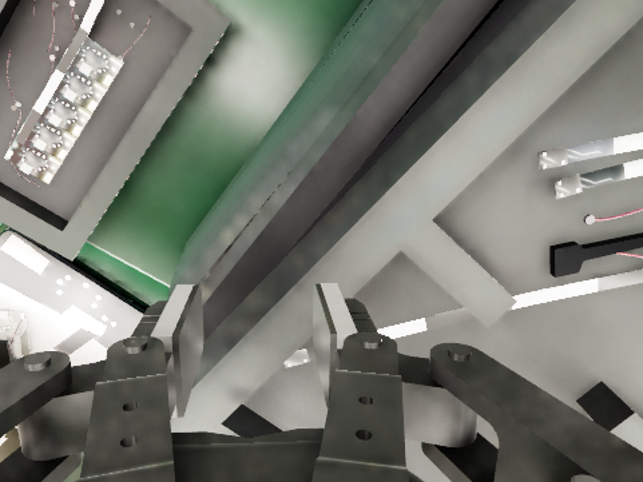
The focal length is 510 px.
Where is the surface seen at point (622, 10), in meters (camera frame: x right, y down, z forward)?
(0.093, -0.071, 0.163)

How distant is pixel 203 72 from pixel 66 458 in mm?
335

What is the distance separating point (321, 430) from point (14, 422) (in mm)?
55

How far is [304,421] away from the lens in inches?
9.27

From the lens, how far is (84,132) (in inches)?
15.01

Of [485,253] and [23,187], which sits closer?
[485,253]

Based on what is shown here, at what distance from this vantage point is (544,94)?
17.0 cm

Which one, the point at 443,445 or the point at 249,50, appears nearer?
the point at 443,445

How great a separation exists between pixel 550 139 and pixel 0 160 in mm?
378

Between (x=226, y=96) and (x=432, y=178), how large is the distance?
263 millimetres

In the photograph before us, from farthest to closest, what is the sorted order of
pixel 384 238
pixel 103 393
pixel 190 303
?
pixel 384 238
pixel 190 303
pixel 103 393

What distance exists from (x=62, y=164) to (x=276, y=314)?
0.931 feet

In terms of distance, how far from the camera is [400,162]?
0.602 ft

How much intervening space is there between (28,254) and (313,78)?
27.0cm

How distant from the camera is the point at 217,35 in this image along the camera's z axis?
0.352 metres

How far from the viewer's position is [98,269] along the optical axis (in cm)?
45.8

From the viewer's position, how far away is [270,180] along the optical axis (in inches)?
10.90

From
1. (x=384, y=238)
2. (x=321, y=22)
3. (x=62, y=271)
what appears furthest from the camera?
(x=62, y=271)

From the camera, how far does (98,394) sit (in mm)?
84

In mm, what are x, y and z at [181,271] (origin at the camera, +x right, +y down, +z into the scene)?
(-96, 21, 346)

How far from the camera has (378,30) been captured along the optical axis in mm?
286

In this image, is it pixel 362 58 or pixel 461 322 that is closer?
pixel 461 322

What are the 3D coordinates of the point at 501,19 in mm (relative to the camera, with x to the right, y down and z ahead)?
(69, -86, 202)
